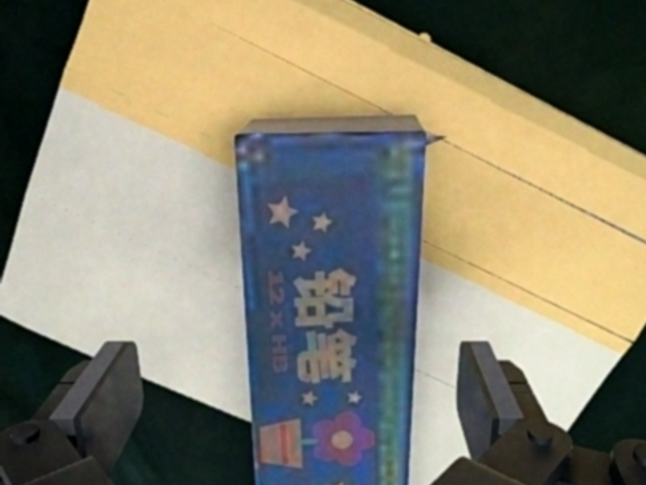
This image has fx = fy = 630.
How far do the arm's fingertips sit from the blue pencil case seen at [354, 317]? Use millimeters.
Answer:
28
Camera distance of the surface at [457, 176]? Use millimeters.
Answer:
208
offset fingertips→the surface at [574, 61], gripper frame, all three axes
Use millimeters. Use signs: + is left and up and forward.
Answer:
(-86, +76, +56)
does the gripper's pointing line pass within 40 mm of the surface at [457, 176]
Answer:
no
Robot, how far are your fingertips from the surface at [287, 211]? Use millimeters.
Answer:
43
